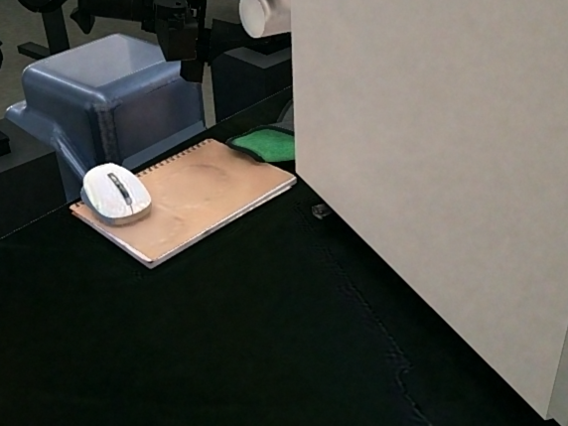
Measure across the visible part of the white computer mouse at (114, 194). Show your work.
Real size ≈ 5.7 cm
Opposite edges: (96, 214), (134, 175)
Size in the image = √((134 - 96)² + (214 - 175)²) = 54 px
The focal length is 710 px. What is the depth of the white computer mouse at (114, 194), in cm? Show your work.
Depth = focal length · real size / size in the image = 710 · 5.7 / 54 = 74.9 cm
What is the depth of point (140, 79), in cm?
101.7
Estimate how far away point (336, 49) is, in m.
0.603
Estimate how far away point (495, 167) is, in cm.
45.2
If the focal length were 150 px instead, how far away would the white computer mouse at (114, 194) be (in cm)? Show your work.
Depth = focal length · real size / size in the image = 150 · 5.7 / 54 = 15.8 cm
